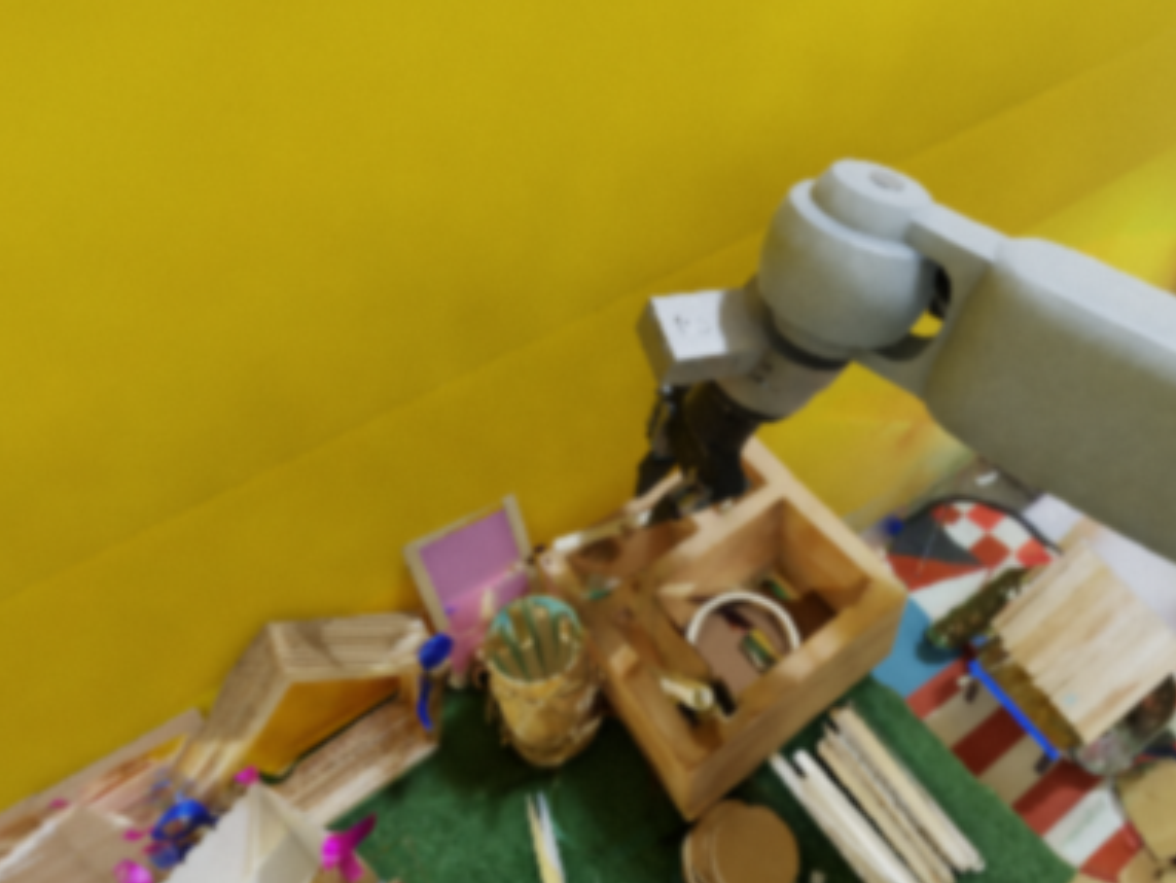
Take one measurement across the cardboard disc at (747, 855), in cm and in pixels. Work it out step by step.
Actual size ≈ 5.7 cm
Edge pixels: (713, 855), (799, 855)
Size in pixels = 799 - 713 = 86 px
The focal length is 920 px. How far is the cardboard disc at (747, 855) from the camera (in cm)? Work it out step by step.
Distance = focal length × actual size / size in pixels = 920 × 5.7 / 86 = 61.0 cm
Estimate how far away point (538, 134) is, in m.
0.493
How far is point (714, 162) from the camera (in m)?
0.586
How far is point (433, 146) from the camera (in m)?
0.461
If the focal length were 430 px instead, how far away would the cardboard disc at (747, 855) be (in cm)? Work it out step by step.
Distance = focal length × actual size / size in pixels = 430 × 5.7 / 86 = 28.5 cm
